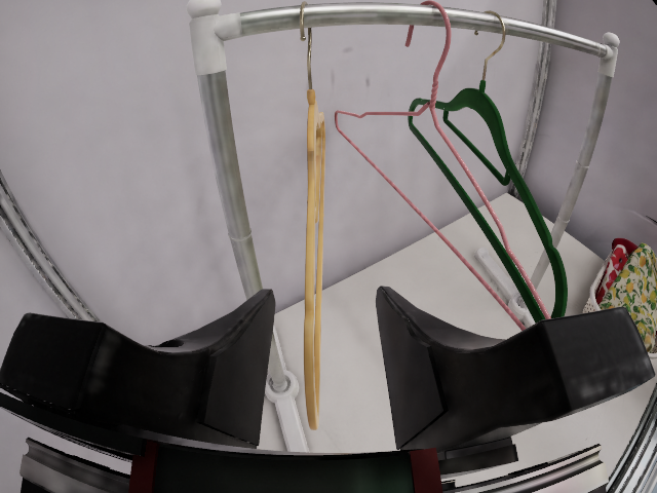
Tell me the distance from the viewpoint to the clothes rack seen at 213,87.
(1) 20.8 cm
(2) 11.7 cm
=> (1)
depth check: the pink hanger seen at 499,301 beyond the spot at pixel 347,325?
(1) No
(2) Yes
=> (1)
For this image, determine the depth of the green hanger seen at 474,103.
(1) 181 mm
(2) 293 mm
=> (2)
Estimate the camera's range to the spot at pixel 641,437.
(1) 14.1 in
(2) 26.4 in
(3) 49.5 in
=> (1)
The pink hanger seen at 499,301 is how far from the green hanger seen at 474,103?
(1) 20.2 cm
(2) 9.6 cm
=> (1)
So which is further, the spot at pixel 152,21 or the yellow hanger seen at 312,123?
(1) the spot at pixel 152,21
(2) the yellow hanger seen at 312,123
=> (1)
